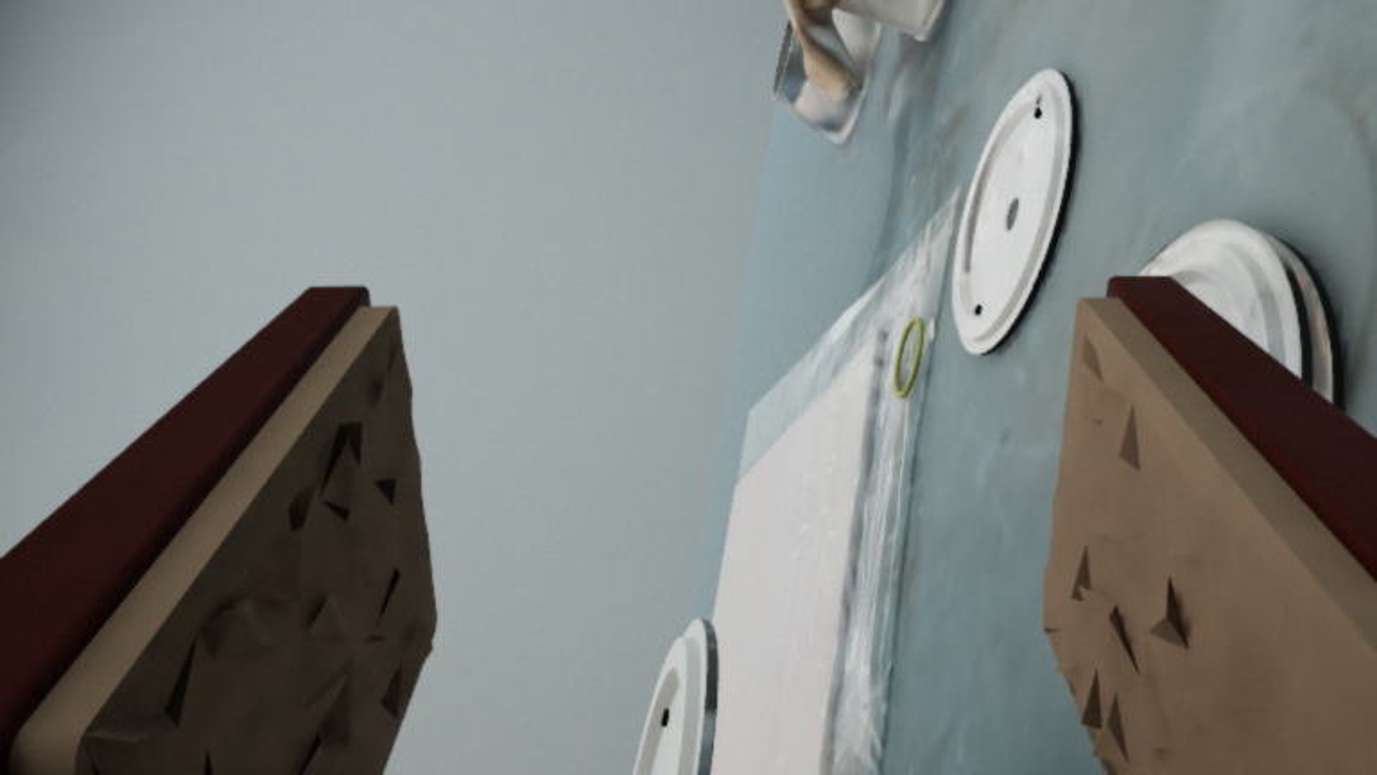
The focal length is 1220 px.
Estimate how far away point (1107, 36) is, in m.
0.352
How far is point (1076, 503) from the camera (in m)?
0.068
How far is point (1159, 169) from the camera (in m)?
0.298
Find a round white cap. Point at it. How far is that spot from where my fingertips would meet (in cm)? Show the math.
Where the fingertips would meet: pixel (735, 469), depth ≈ 7.4 cm
Round white cap: pixel (999, 268), depth ≈ 39.8 cm
Ahead = object depth - fingertip depth = 39.8 - 7.4 = 32.4 cm
Right of the fingertips ≈ 9.9 cm
Down from the fingertips ≈ -4.4 cm
Straight-line distance = √(ahead² + right² + down²) = √(32.4² + 9.9² + (-4.4)²) = 34.2 cm
